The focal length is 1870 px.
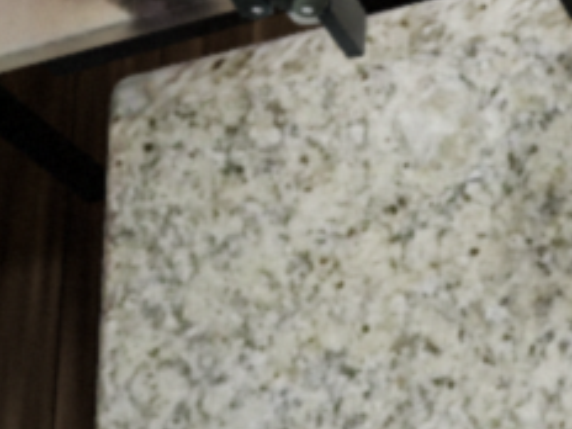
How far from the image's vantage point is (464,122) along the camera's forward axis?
108.8cm

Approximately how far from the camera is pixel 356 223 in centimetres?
109.2

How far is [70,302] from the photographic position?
234.1 centimetres

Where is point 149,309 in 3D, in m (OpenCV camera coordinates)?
(-0.083, 0.057, 1.131)

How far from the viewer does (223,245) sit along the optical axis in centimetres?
112.7

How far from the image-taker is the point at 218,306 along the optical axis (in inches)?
43.71

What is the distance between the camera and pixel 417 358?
1.038m

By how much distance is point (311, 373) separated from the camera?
1.064 m

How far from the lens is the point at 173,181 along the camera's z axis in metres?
1.163

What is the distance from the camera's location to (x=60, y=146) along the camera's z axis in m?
2.270
